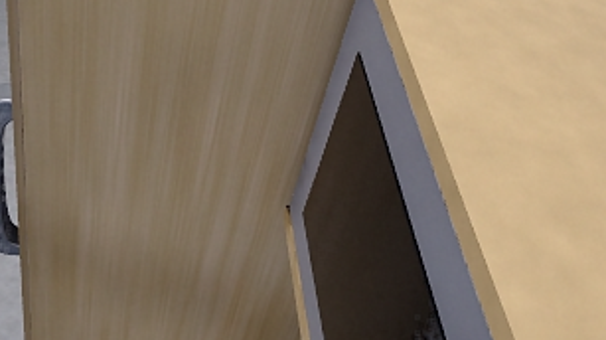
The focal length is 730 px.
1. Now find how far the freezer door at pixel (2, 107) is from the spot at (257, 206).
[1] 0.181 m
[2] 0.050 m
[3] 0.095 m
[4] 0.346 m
[1]
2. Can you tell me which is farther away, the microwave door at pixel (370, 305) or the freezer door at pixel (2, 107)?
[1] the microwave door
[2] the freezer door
[2]
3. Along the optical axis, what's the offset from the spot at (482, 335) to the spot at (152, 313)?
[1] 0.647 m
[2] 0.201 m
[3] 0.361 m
[3]
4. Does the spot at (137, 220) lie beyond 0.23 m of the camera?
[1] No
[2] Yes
[2]
